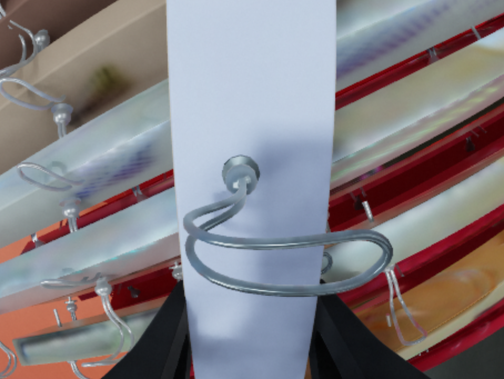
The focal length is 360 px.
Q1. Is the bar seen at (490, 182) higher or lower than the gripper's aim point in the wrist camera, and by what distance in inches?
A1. up: 0.7 inches

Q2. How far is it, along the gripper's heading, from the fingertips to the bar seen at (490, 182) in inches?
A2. 1.0 inches

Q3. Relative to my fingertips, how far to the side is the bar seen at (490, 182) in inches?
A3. right: 3.7 inches

